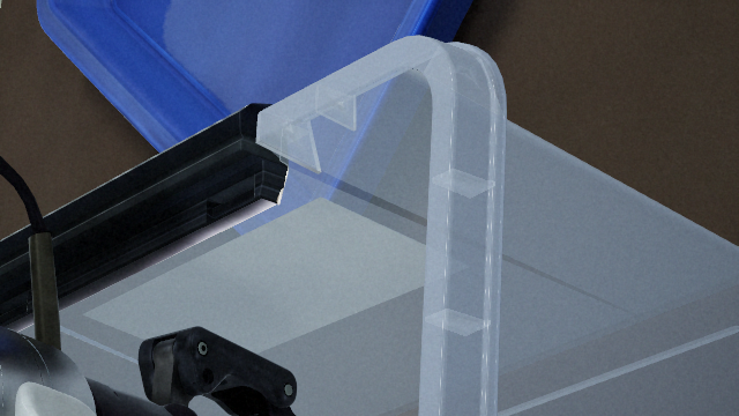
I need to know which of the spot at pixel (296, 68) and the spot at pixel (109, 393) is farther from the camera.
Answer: The spot at pixel (296, 68).
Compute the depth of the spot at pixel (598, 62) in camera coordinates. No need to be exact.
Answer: 40 inches.
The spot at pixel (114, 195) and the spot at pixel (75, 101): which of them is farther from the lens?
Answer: The spot at pixel (75, 101).
